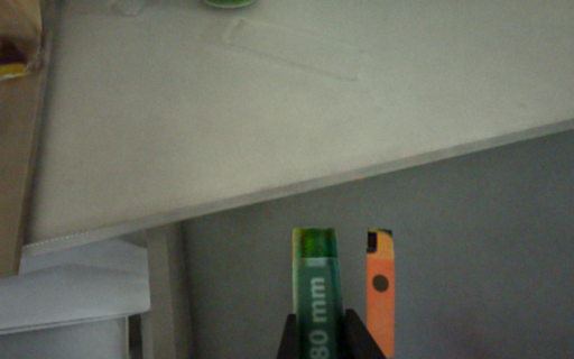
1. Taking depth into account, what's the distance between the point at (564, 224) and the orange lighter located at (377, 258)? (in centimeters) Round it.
Approximately 13cm.
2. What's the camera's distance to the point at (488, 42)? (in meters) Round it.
0.17m.
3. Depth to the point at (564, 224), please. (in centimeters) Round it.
Somewhere near 20cm.
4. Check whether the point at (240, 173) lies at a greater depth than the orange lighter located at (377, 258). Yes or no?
no
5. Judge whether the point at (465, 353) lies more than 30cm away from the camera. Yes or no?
no
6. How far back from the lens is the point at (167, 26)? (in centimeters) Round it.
It's 18cm away.
